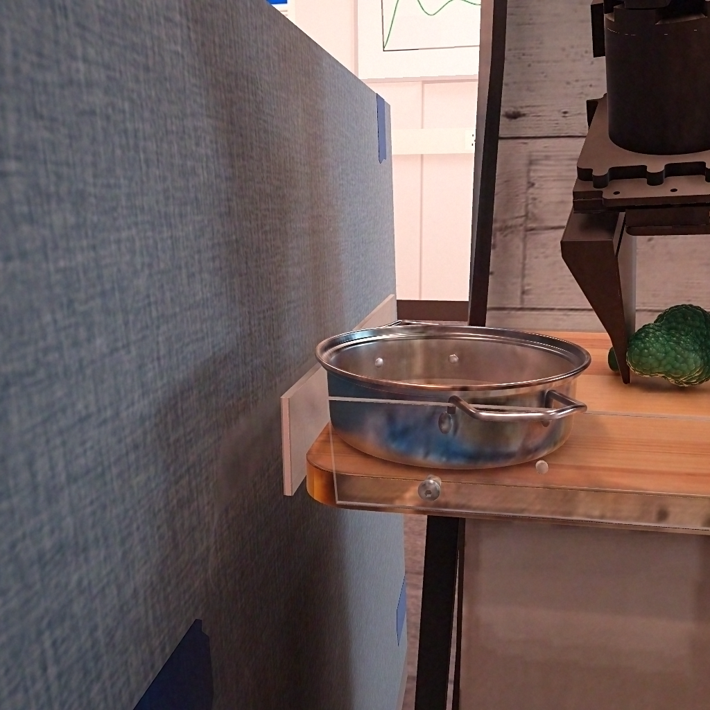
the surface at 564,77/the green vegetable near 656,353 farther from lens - the surface at 564,77
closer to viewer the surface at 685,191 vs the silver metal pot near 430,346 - the surface at 685,191
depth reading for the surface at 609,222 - 28.6cm
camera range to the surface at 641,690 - 24.6cm
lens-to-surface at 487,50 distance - 38.7cm
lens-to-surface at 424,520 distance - 131.6cm
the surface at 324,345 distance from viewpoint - 26.8cm
